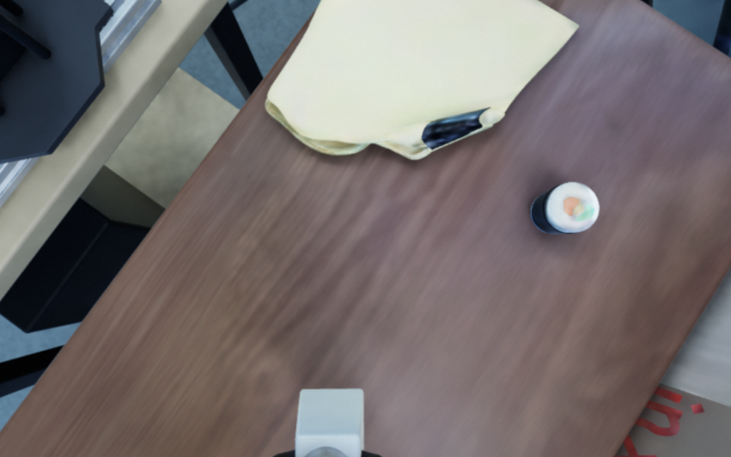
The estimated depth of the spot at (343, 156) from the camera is 271 mm.
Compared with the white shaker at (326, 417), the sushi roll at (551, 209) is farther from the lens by 58 mm.
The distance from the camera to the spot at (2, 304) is 450 mm.
